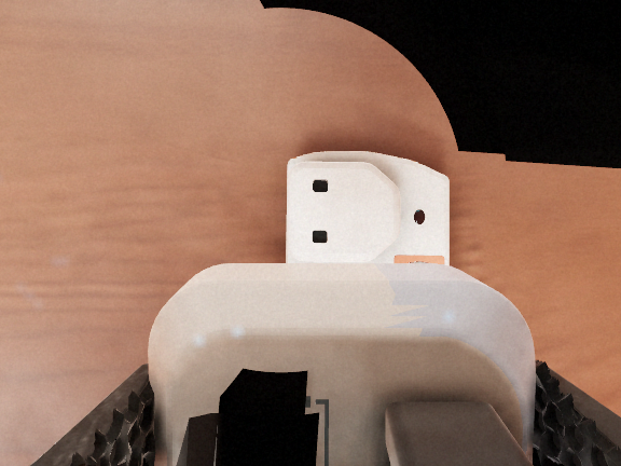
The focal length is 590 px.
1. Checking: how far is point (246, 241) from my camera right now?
25.7 cm
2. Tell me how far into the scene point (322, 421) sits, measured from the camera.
8.8 cm
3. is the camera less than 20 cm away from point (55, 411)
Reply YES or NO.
NO
